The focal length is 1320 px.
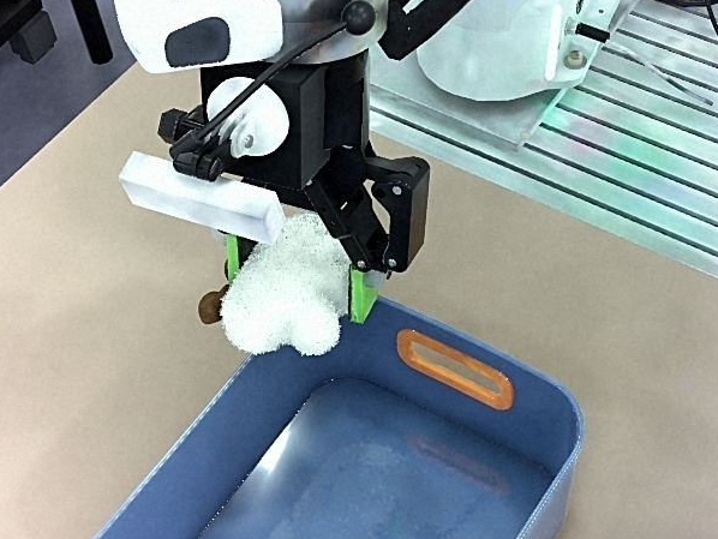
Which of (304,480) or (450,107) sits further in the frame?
(450,107)

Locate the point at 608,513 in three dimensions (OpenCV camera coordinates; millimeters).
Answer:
(152, 149, 803)

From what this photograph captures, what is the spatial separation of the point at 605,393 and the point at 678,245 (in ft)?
0.973

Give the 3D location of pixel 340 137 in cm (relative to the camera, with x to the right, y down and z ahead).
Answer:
(-0.9, -6.6, 66.3)

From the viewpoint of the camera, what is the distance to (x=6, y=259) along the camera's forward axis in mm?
979

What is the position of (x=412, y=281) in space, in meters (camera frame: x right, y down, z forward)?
(0.038, 0.008, 0.930)

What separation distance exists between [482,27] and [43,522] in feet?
1.886

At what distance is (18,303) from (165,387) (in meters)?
0.139

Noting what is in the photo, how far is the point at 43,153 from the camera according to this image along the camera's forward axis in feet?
3.430

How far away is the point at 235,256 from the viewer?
753mm

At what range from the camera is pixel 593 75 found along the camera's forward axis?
4.104 feet

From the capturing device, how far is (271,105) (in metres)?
0.616

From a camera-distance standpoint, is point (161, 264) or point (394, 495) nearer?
point (394, 495)

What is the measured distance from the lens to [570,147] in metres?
1.195

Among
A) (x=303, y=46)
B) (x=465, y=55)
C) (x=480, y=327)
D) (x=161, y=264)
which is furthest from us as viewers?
(x=465, y=55)

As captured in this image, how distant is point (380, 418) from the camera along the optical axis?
0.848 metres

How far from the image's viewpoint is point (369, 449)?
833mm

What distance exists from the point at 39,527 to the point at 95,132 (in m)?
0.349

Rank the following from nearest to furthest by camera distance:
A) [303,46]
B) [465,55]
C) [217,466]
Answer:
1. [303,46]
2. [217,466]
3. [465,55]

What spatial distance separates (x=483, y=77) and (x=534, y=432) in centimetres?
47.7

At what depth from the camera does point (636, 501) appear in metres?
0.806

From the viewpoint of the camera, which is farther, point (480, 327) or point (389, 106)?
point (389, 106)

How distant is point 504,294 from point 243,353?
18.5 cm
